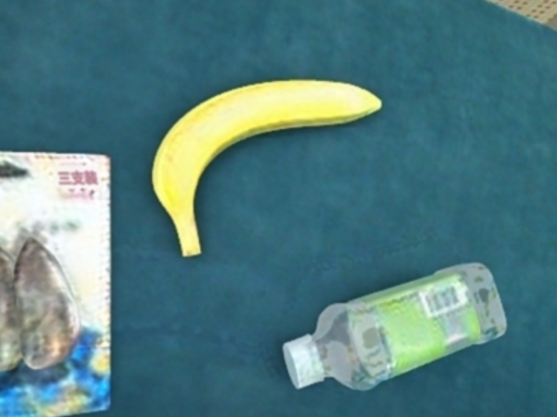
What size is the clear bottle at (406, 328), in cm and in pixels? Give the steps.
Physical size ~ 13.8 cm
Opposite edges: (321, 356), (499, 299)
Size in the image = sqrt((499 - 321)**2 + (356 - 299)**2) = 187 px
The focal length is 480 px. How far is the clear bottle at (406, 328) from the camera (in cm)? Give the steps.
Distance = focal length * physical size / size in the image = 480 * 13.8 / 187 = 35.4 cm
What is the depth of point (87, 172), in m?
0.331
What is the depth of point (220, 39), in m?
0.382
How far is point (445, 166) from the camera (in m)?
0.426
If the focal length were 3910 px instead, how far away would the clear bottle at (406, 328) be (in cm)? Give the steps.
Distance = focal length * physical size / size in the image = 3910 * 13.8 / 187 = 288.5 cm
